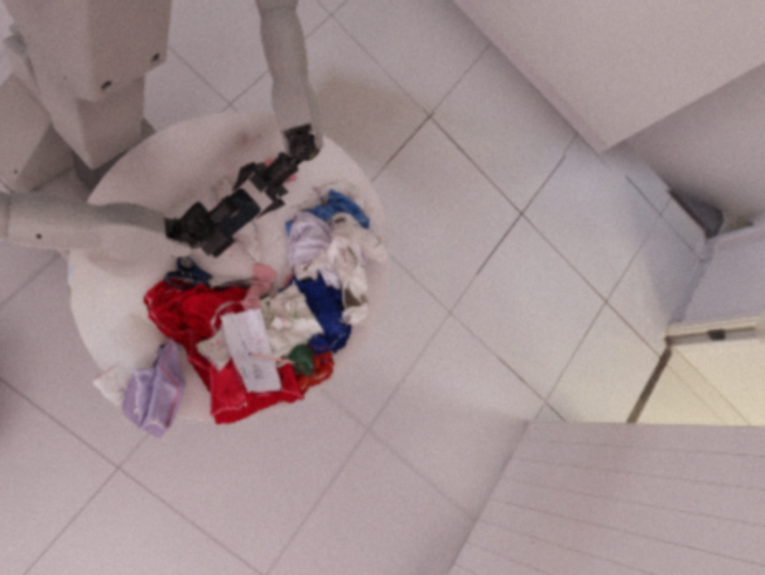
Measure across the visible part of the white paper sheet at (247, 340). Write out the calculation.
Real span ≈ 21.7 cm
Edges: (240, 311), (262, 392)
Apparent span = √((262 − 240)² + (392 − 311)²) = 84 px
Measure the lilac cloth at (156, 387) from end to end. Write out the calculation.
Real span ≈ 22.1 cm
Edges: (140, 429), (175, 341)
Apparent span = √((175 − 140)² + (429 − 341)²) = 95 px
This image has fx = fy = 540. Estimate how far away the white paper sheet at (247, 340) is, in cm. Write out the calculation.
Distance from the camera = focal length × real span ÷ apparent span = 540 × 21.7 ÷ 84 = 139.5 cm
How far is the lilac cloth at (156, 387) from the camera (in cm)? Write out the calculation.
Distance from the camera = focal length × real span ÷ apparent span = 540 × 22.1 ÷ 95 = 125.6 cm
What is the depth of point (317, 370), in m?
1.488
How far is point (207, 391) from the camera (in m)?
1.411
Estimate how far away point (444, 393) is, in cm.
239.8
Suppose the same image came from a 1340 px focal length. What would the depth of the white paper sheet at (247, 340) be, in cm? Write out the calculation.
Distance from the camera = focal length × real span ÷ apparent span = 1340 × 21.7 ÷ 84 = 346.2 cm
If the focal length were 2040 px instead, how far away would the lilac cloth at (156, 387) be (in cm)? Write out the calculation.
Distance from the camera = focal length × real span ÷ apparent span = 2040 × 22.1 ÷ 95 = 474.6 cm
